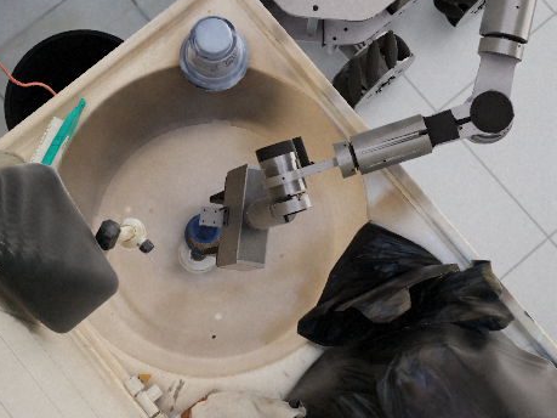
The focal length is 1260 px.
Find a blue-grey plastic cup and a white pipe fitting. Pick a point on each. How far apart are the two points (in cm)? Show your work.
Blue-grey plastic cup: pixel (215, 38), depth ≈ 175.8 cm
White pipe fitting: pixel (130, 384), depth ≈ 174.2 cm
Offset in the image plane ≈ 49.6 cm
Depth offset = 175.8 - 174.2 = 1.6 cm
Distance = √(offset in the image plane² + depth offset²) = √(49.6² + 1.6²) = 49.6 cm
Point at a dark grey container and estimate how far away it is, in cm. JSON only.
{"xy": [21, 253], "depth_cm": 127.2}
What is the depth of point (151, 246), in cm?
155.7
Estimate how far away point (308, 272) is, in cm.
200.5
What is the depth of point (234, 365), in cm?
184.8
